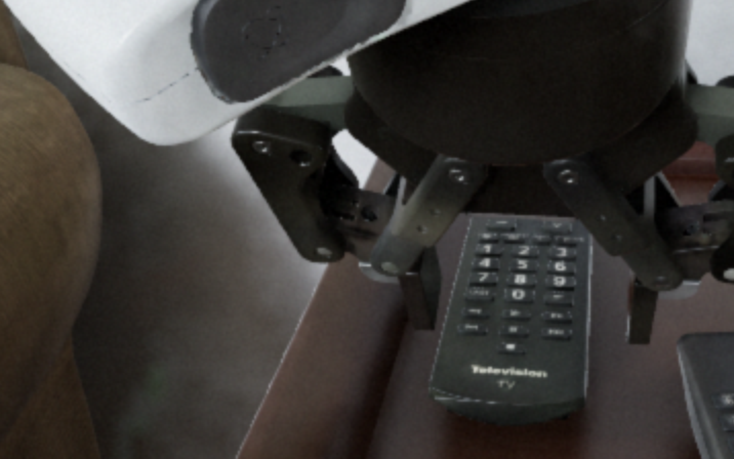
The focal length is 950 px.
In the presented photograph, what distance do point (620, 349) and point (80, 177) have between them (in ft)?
1.19

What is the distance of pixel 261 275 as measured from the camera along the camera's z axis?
0.73 m

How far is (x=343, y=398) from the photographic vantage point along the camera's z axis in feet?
1.02

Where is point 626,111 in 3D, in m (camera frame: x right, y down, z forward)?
(0.051, -0.023, 0.181)

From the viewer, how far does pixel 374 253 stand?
0.27 metres

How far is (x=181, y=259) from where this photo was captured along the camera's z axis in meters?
0.73

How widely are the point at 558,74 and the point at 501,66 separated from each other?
0.01 meters

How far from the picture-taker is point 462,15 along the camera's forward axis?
0.15 metres

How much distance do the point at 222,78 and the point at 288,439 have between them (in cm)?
18.4

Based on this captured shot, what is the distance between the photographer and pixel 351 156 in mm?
663

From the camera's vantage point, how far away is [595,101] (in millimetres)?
175

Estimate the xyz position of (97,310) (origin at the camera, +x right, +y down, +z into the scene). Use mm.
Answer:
(-210, 65, 774)

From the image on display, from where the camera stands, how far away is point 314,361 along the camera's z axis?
12.55 inches

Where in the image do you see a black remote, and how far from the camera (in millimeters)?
(525,271), 357 millimeters
